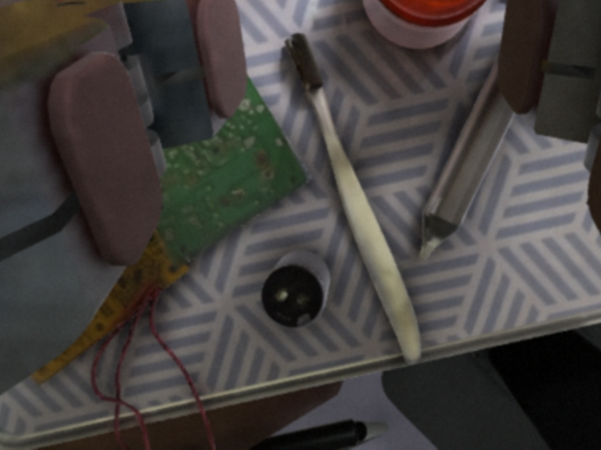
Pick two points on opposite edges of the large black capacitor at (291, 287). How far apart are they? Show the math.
Actual span ~ 3.3 cm
Endpoints: (263, 282), (326, 295)
Span in pixels = sqrt((326 - 263)**2 + (295 - 282)**2) = 64 px
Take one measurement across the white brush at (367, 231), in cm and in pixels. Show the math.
Actual span ~ 19.6 cm
Endpoints: (290, 35), (418, 359)
Span in pixels = sqrt((418 - 290)**2 + (359 - 35)**2) = 348 px
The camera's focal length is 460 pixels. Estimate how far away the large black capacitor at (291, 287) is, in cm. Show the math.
Depth = focal length * actual span / span in pixels = 460 * 3.3 / 64 = 23.7 cm
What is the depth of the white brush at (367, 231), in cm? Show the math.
Depth = focal length * actual span / span in pixels = 460 * 19.6 / 348 = 25.9 cm
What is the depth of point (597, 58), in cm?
10.1
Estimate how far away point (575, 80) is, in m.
0.105
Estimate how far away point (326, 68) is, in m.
0.266
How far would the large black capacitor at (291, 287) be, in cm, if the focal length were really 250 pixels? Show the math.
Depth = focal length * actual span / span in pixels = 250 * 3.3 / 64 = 12.9 cm
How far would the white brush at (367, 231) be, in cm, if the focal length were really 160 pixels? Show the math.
Depth = focal length * actual span / span in pixels = 160 * 19.6 / 348 = 9.0 cm
